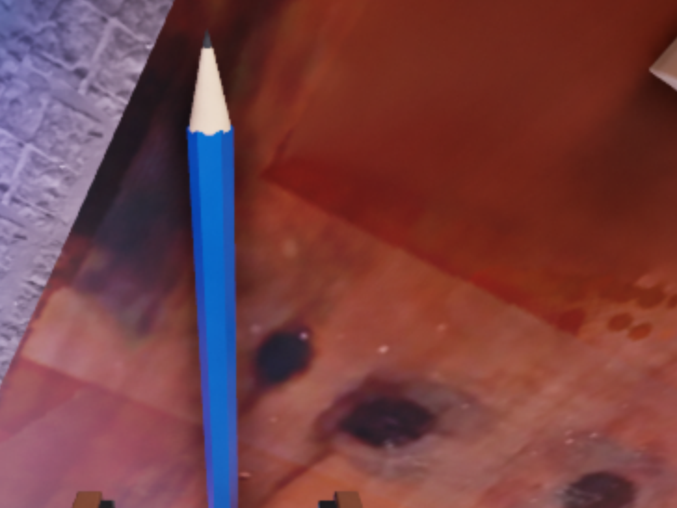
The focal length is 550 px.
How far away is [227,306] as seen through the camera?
104mm

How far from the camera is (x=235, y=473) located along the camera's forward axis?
130mm

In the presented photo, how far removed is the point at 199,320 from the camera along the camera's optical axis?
0.349 feet

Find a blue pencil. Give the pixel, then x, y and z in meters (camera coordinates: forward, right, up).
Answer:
(216, 371), at (0.110, -0.028, -0.024)

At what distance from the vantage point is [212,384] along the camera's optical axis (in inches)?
4.41
